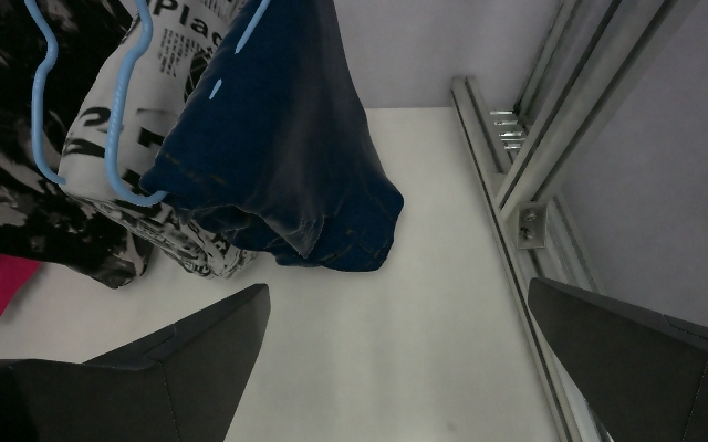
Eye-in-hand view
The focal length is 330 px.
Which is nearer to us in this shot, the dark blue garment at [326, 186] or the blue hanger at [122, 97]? the blue hanger
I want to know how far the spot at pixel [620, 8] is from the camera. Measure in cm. 22.0 centimetres
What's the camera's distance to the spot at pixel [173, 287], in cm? 41.6 centimetres
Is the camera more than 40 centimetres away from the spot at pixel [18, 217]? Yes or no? no
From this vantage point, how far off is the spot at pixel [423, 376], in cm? 34.8 centimetres
